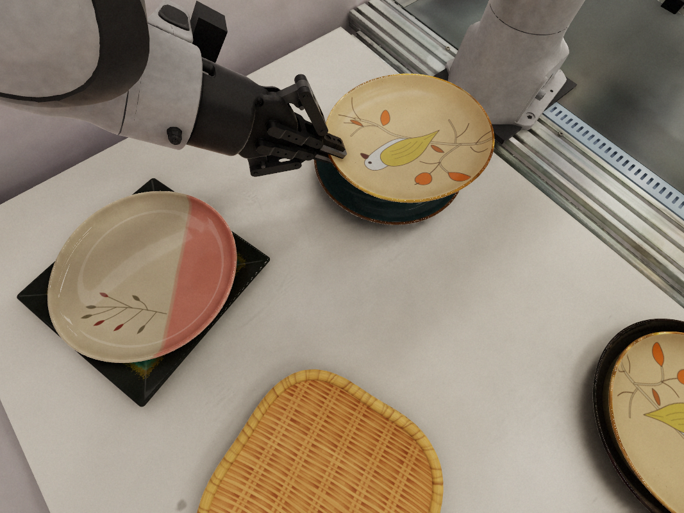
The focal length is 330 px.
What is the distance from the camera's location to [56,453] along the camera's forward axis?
1.171 feet

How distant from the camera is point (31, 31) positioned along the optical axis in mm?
126

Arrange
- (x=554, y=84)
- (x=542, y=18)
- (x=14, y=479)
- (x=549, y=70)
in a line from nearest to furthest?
1. (x=14, y=479)
2. (x=542, y=18)
3. (x=549, y=70)
4. (x=554, y=84)

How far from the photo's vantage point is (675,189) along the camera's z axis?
497mm

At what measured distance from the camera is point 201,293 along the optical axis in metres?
0.398

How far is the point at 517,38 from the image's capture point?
423 millimetres

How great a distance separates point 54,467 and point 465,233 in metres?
0.547

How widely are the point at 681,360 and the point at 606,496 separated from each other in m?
0.183

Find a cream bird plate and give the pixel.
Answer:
(403, 118)

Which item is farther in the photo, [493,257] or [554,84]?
[554,84]

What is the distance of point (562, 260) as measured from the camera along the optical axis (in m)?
0.453

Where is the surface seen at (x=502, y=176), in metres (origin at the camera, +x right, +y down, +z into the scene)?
(0.249, -0.123, 0.505)

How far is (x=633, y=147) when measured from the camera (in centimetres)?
52.5

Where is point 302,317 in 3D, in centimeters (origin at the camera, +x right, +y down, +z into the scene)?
(-4.9, 7.6, 41.6)

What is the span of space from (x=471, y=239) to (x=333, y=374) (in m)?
0.267

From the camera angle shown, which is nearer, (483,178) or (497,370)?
(497,370)

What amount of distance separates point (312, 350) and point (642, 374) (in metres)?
0.389

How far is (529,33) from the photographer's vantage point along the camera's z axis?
1.357 feet
